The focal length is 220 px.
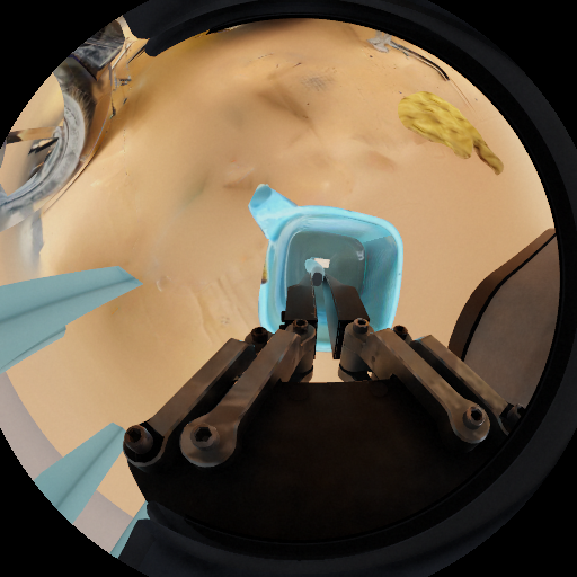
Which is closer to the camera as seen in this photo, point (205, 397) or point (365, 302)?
point (205, 397)

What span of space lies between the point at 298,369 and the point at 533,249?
0.518 meters

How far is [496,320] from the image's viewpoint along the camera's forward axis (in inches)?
8.36

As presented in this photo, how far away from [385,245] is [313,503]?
9.18 inches

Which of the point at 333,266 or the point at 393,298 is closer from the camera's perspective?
the point at 393,298

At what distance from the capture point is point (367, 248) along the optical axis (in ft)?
0.881

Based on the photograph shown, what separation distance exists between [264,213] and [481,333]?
33.8 cm

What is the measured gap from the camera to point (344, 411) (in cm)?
4.2

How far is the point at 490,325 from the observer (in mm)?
220

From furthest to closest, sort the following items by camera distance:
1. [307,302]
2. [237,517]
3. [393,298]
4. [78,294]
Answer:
1. [78,294]
2. [393,298]
3. [307,302]
4. [237,517]

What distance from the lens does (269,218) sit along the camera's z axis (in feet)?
0.656

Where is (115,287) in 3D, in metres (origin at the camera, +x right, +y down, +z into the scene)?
(-0.300, -0.001, 0.301)

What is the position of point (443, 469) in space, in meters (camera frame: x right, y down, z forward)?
(0.031, 0.036, 0.025)

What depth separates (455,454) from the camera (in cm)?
2.7

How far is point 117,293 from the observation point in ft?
0.932

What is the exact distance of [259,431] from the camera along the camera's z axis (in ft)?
0.126

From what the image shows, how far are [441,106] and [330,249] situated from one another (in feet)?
1.349

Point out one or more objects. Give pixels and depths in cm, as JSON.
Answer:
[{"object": "yellow rag", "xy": [424, 120], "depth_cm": 27.0}, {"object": "light blue plastic stool", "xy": [104, 454], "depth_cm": 31.0}]
